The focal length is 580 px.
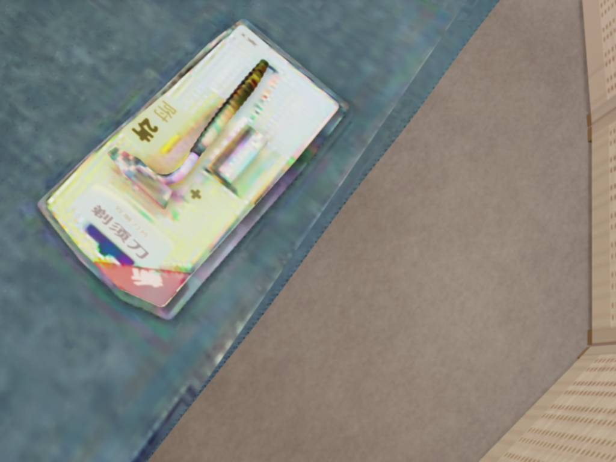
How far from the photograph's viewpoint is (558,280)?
47.68 inches

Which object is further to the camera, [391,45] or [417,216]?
[417,216]

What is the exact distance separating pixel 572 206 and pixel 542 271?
0.17m

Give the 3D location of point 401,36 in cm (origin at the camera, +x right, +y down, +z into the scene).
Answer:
(7.0, -14.5, 43.1)

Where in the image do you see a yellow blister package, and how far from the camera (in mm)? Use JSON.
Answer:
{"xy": [195, 209], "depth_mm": 370}

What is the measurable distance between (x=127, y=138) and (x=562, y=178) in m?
1.13

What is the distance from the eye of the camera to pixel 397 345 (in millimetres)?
1127

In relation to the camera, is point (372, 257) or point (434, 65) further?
point (372, 257)

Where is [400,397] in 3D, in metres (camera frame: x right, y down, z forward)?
(0.178, 0.319, 1.103)

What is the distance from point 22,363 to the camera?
33.8 centimetres

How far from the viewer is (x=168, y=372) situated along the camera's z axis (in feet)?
1.15

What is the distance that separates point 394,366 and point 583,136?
0.68 metres

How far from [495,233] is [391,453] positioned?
0.50 metres

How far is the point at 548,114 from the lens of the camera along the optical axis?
4.289ft

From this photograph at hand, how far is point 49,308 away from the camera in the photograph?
34.8 cm

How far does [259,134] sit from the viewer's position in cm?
38.1

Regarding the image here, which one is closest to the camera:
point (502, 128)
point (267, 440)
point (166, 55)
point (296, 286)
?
point (166, 55)

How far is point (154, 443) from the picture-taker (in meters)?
0.34
